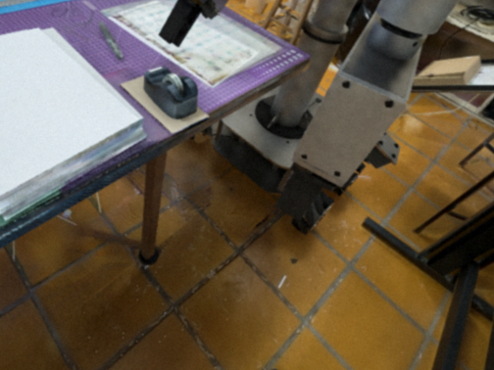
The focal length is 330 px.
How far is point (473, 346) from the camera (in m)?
1.159
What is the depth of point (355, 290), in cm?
123.0
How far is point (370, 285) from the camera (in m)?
1.254
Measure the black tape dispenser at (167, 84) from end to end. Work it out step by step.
Real size ≈ 10.2 cm
Endpoints: (152, 69), (194, 112)
Size in the image = sqrt((194 - 152)^2 + (112 - 69)^2) = 60 px
